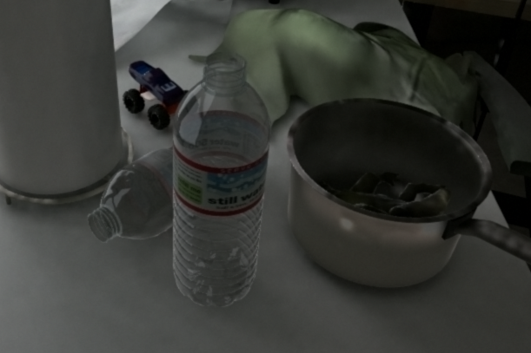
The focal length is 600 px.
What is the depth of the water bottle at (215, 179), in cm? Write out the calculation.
Real size ≈ 6.0 cm
Edge pixels: (172, 179), (265, 179)
Apparent size = 265 − 172 = 93 px
Distance from the camera = focal length × real size ÷ apparent size = 600 × 6.0 ÷ 93 = 38.7 cm
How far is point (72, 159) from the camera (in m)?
0.502
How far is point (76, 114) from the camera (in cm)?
48.0
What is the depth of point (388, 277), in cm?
44.4
